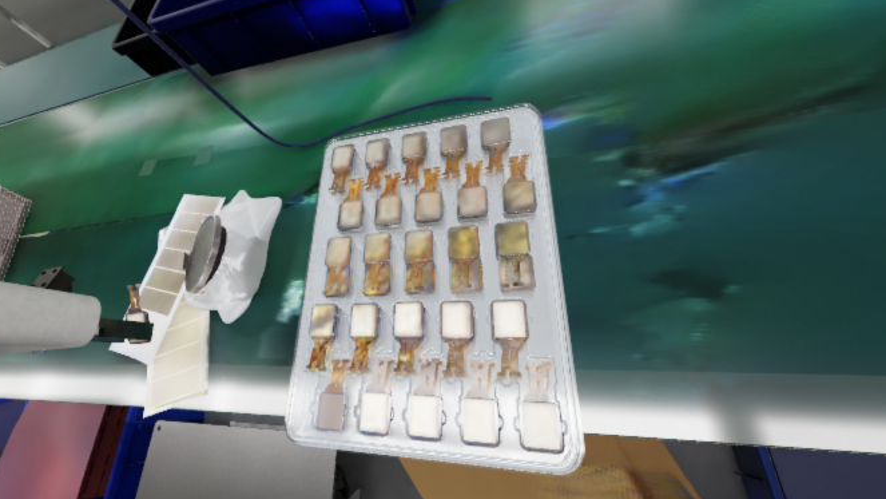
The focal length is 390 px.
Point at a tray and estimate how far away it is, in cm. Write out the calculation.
Pixel: (477, 173)
Edge pixels: (430, 462), (472, 112)
Apparent size = √((472 − 430)² + (462 − 112)²) = 353 px
Real size ≈ 38.8 cm
Depth = focal length × real size ÷ apparent size = 390 × 38.8 ÷ 353 = 42.9 cm
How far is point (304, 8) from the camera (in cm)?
68.4
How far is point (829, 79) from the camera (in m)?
0.426
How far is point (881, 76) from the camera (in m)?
0.410
